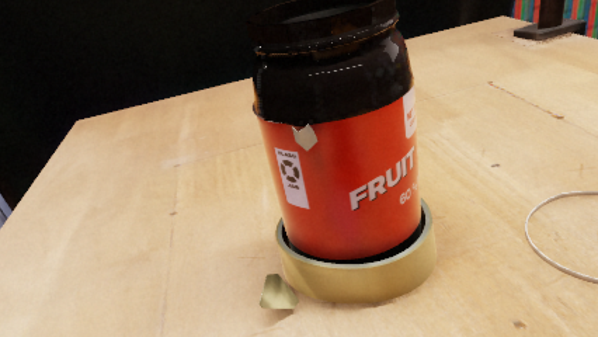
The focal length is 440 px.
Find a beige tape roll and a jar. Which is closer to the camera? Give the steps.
Beige tape roll: at (303, 277), depth ≈ 22.0 cm
Jar: at (329, 193), depth ≈ 18.8 cm
Comparison: 18.8 < 22.0
Closer: jar
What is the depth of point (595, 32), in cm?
91.6
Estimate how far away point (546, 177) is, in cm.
27.9
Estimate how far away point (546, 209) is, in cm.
25.3
